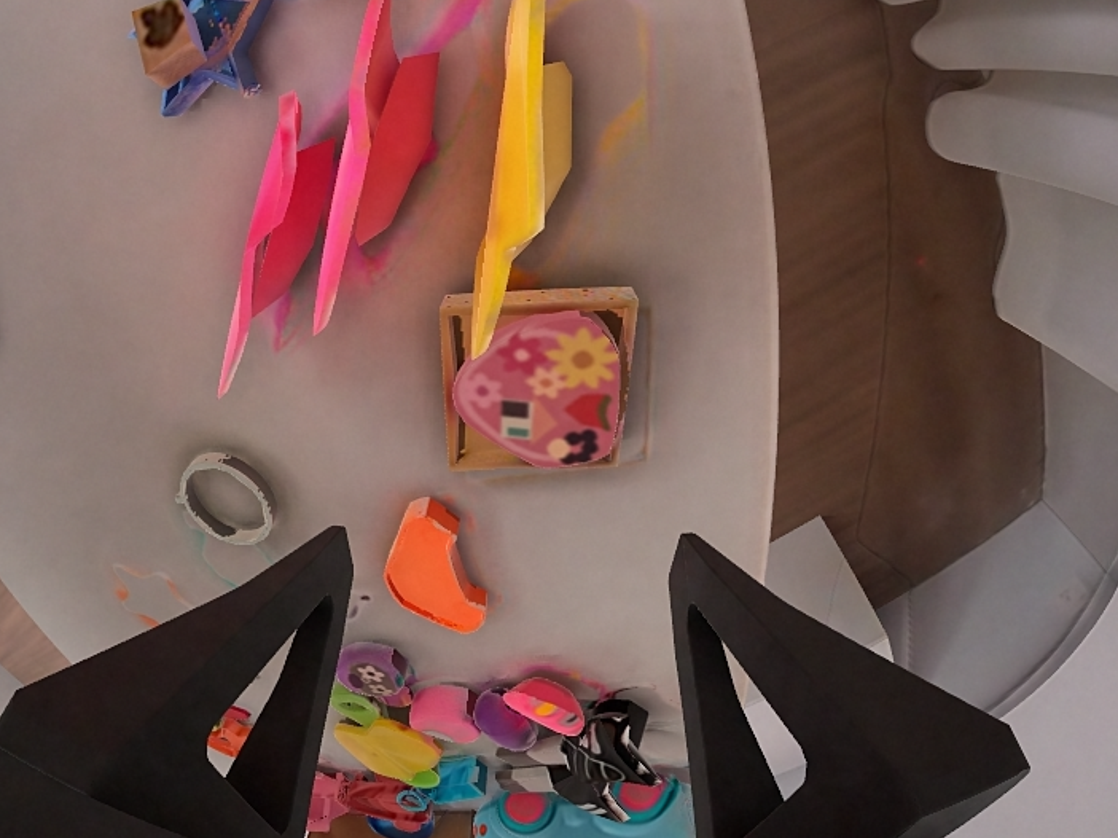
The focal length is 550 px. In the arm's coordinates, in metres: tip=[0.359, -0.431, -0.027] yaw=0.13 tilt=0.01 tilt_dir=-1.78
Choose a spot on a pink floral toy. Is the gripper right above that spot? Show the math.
Pink floral toy: pixel (562, 415)
Going straight down, the gripper lands at: (516, 418)
Error right in the picture ~ 0.013 m
Error up in the picture ~ 0.002 m
Picture right, in the arm's axes = (cos(yaw), sin(yaw)) = (cos(0.13), sin(0.13)) = (0.992, 0.130)
Picture up, in the arm's axes = (-sin(yaw), cos(yaw)) = (-0.130, 0.992)
Move = error right * picture right + error up * picture up = 0.013 * (0.992, 0.130) + 0.002 * (-0.130, 0.992) = (0.013, 0.004) m
Target = tip + move = (0.359, -0.431) + (0.013, 0.004) = (0.372, -0.427) m
Length of the move = sqrt(0.013**2 + 0.004**2) = 0.014 m
Lined up (within 0.02 m)? 0.014 < 0.02, so yes
